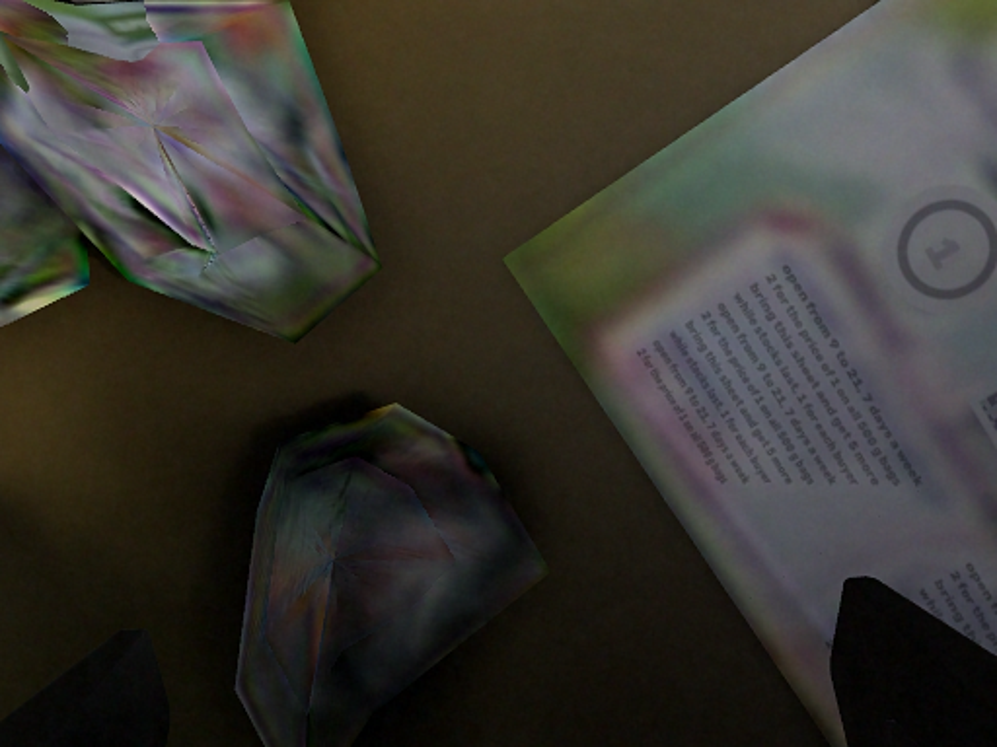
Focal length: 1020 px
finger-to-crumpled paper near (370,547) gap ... 4.6 cm
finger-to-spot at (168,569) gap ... 7.9 cm
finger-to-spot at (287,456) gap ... 5.6 cm
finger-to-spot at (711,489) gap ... 6.6 cm
